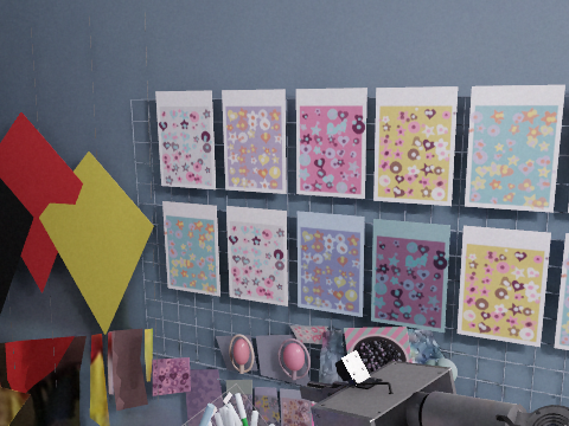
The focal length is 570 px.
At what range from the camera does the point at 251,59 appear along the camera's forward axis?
162.9 cm

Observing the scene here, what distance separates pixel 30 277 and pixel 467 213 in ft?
5.410

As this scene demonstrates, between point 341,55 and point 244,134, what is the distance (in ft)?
1.136

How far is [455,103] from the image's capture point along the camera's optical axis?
54.27 inches

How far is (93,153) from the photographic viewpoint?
1937 mm

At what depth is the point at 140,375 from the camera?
1994 mm

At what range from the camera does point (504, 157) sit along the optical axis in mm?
1369

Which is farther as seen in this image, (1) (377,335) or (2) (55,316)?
(2) (55,316)

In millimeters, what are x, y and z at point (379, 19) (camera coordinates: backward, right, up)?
(-1465, 243, 494)

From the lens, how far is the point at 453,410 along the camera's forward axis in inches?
22.04

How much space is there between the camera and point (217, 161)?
1.746 meters

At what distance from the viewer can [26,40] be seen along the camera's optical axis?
1.949 m

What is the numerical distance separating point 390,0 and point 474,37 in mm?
228

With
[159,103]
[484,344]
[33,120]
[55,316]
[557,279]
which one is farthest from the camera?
[55,316]

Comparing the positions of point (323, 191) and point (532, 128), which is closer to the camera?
point (532, 128)

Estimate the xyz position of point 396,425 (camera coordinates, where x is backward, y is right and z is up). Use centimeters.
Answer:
(-58.5, 11.4, -21.6)

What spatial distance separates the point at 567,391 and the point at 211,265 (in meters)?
1.026

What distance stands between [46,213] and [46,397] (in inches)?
32.02

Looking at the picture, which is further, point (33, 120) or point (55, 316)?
point (55, 316)

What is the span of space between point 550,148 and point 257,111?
0.745 m

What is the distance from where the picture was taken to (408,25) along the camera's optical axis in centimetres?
144.1

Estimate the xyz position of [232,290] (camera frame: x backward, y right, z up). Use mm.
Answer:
(-1761, -160, -240)

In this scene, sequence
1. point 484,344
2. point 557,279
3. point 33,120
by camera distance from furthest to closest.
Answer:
1. point 33,120
2. point 484,344
3. point 557,279
